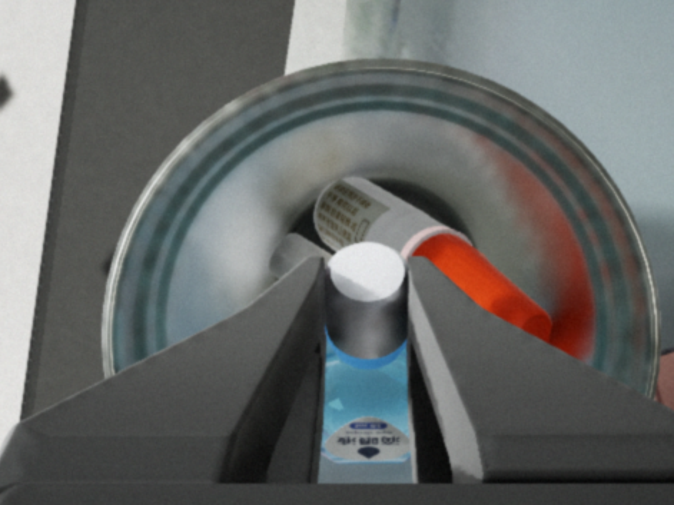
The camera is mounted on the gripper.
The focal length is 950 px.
I want to know how far the point at (153, 281) is from the camera. Give it in centimetres. 16.0
Let me know the depth of the point at (567, 304). Give it in centimetres. 18.0
Kindly provide the distance between the point at (670, 385) and the point at (567, 304). Give it in centimetres. 11.0
So how far away from us is the point at (670, 385) in this picture, in centimetres? 27.2
If you measured straight from the point at (153, 281) to the point at (301, 325) with a ruler, what would you get, in centimetres? 5.2
distance the point at (505, 291) and the point at (242, 123)
Give it in centimetres. 7.0
How far is the point at (140, 437) from where the picture was taken, in centimetres? 7.6
